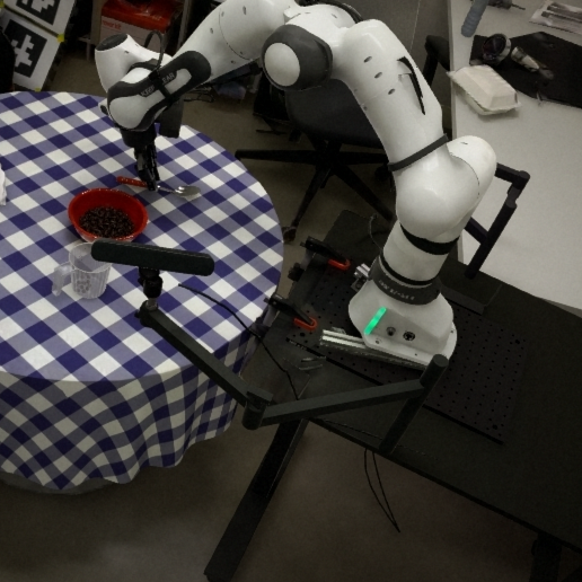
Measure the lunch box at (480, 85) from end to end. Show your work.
Real size ≈ 19.2 cm
Opposite edges: (462, 67), (506, 111)
Size in pixels = √((506 − 462)² + (111 − 67)²) = 62 px
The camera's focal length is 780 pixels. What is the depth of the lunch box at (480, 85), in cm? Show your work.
Depth = focal length × real size / size in pixels = 780 × 19.2 / 62 = 241.5 cm
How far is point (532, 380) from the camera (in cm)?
160.2
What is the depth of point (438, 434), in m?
1.447
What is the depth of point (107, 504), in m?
2.071
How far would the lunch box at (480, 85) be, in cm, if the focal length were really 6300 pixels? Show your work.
Depth = focal length × real size / size in pixels = 6300 × 19.2 / 62 = 1951.0 cm
